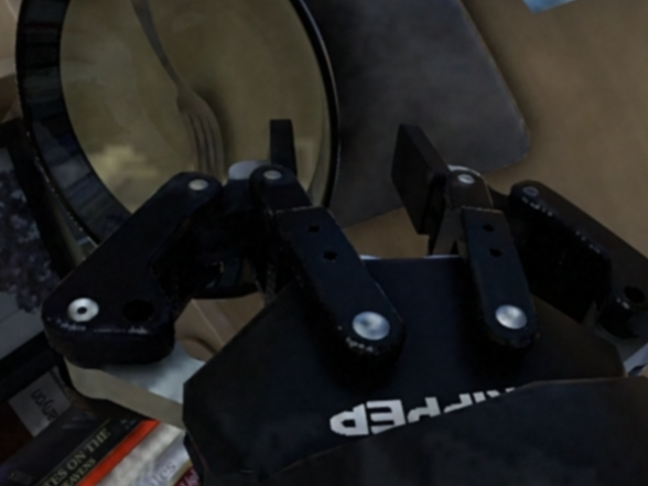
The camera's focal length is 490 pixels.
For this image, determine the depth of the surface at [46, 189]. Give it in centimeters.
37.5 cm

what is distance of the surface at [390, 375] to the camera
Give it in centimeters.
7.8 cm

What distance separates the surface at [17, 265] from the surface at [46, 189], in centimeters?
7.2 cm

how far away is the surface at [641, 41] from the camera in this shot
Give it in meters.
0.177 m

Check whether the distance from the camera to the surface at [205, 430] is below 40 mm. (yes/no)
No

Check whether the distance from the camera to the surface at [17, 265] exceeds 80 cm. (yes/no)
No

